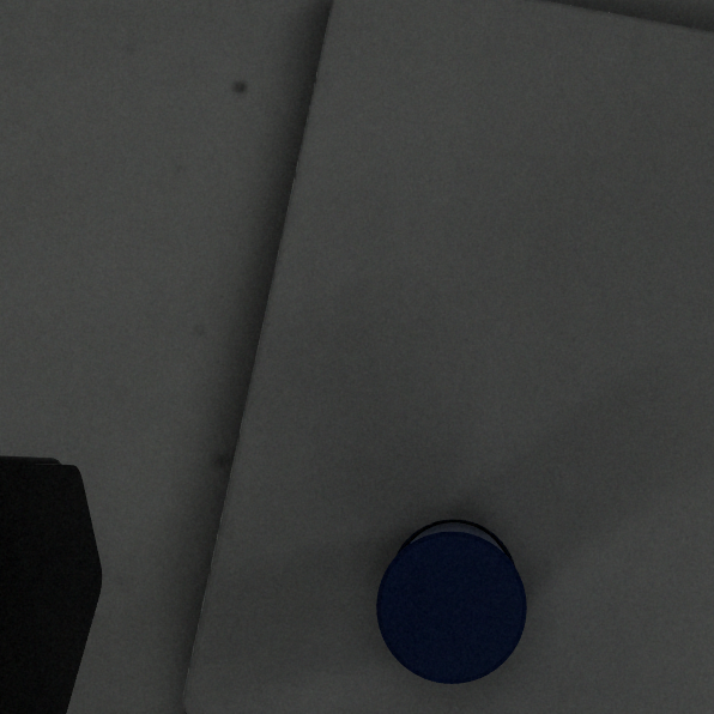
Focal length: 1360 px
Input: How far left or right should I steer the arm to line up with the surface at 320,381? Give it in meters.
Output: I'd say 0.017 meters to the left.
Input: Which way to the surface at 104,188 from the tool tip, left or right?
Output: Confirmed: left.
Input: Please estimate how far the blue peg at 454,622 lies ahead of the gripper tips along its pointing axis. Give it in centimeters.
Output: 2.8 centimeters in the pointing direction.
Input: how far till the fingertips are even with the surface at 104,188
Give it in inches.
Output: 4.1 inches.
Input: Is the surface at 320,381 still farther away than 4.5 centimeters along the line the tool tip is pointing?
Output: Yes
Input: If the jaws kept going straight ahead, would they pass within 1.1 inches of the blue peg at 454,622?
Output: No
